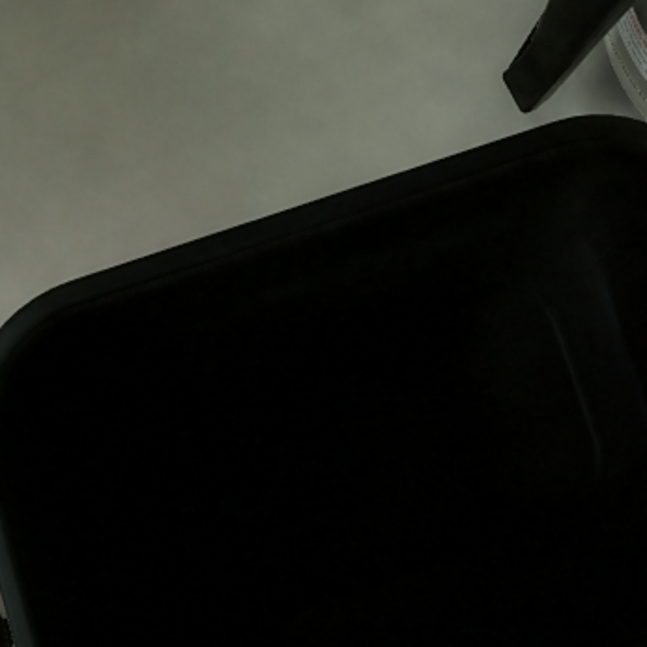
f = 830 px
farther object (the spot at pixel (77,488) | the black bin at pixel (335,404)) ... black bin at pixel (335,404)
farther object (the spot at pixel (71,619) | the spot at pixel (287,113)) ... spot at pixel (287,113)
farther object (the spot at pixel (272,358) | the spot at pixel (434,234)) ... spot at pixel (272,358)
camera depth of the spot at pixel (373,358) (inches) ... 13.9
lens-to-spot at pixel (487,85) distance (inches) ... 14.6
Distance (the black bin at pixel (335,404), the spot at pixel (272,358)) (inches) ... 1.3
